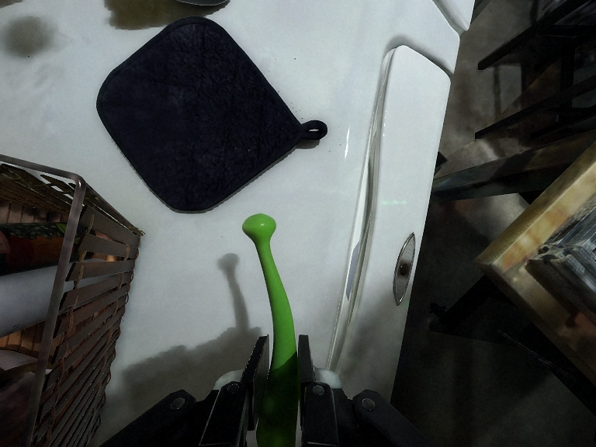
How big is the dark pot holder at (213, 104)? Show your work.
Physical size ≈ 16.8 cm
Opposite edges: (146, 43), (254, 176)
Size in the image = sqrt((254 - 146)^2 + (176 - 43)^2) = 171 px
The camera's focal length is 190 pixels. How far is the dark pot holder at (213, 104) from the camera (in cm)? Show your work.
Distance from the camera = focal length * physical size / size in the image = 190 * 16.8 / 171 = 18.7 cm
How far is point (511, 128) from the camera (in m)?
1.087
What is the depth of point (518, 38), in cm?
90.3
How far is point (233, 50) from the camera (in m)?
0.185
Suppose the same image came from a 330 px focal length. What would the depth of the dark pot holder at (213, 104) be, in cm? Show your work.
Distance from the camera = focal length * physical size / size in the image = 330 * 16.8 / 171 = 32.4 cm
